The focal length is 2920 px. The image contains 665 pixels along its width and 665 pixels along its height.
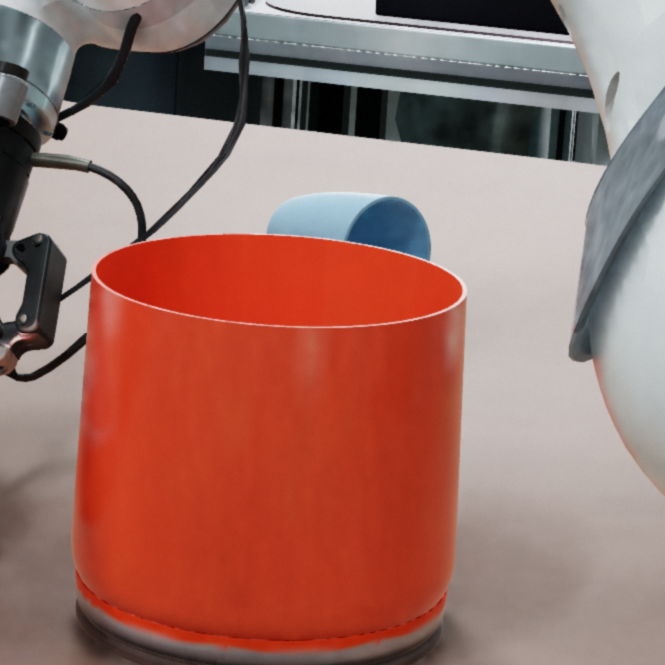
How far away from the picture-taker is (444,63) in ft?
10.496

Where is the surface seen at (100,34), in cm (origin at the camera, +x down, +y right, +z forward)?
(-16.6, -12.9, 162.3)

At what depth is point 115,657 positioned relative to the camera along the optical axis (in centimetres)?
135.8

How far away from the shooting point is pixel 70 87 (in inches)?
132.65

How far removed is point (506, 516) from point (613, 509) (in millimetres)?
65

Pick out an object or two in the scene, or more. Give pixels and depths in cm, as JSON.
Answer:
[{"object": "orange container", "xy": [334, 454], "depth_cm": 130.6}]

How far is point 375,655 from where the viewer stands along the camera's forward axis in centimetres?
134.9

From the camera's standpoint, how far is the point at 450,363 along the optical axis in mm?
1345

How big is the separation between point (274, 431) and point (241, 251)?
180 millimetres

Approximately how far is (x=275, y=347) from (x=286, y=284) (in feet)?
0.580

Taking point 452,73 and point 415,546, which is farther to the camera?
point 452,73

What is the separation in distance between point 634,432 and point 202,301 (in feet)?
2.718

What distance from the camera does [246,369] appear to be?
4.240ft

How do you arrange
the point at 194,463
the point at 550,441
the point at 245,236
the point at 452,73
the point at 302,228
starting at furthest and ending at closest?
1. the point at 452,73
2. the point at 302,228
3. the point at 550,441
4. the point at 245,236
5. the point at 194,463

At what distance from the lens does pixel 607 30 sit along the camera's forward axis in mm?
701

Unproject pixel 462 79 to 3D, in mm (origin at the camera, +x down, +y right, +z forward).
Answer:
(-278, 143, 3200)

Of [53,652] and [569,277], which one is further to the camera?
[569,277]

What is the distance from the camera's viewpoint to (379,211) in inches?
80.15
